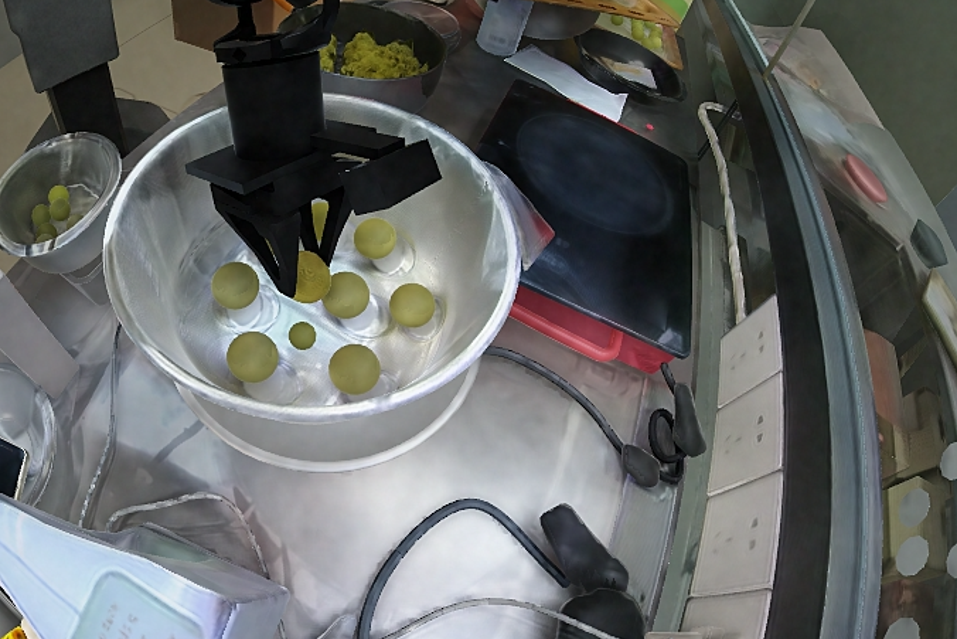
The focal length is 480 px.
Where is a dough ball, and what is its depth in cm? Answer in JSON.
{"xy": [314, 268], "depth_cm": 32.3}
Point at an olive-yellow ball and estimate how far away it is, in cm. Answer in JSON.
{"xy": [411, 296], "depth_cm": 34.4}
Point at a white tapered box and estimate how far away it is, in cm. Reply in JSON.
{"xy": [198, 634], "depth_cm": 12.9}
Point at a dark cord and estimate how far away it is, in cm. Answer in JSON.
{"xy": [388, 567], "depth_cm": 30.6}
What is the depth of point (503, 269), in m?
0.290
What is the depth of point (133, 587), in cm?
13.3
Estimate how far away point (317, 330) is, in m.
0.345
